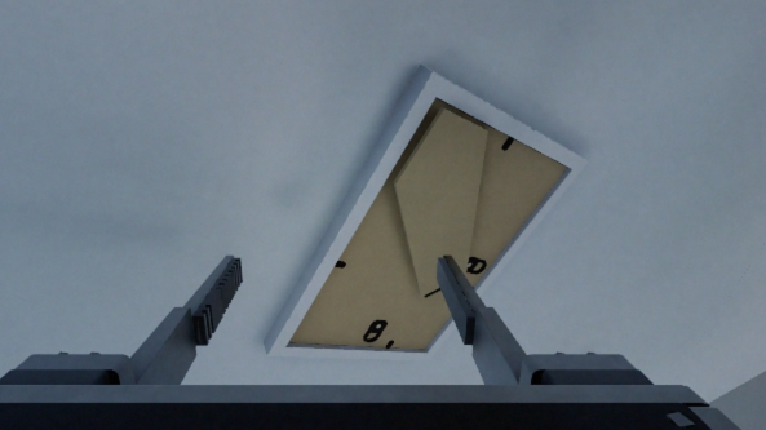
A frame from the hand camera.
[INFO] axial distance tip to the point at (665, 194): 7.0 inches
[INFO] side shift to align with the point at (133, 213): left 3.8 inches
[INFO] estimated depth of the point at (337, 80): 7.9 inches
[INFO] the point at (665, 194) offset left or right of the gripper: right 11.1 inches
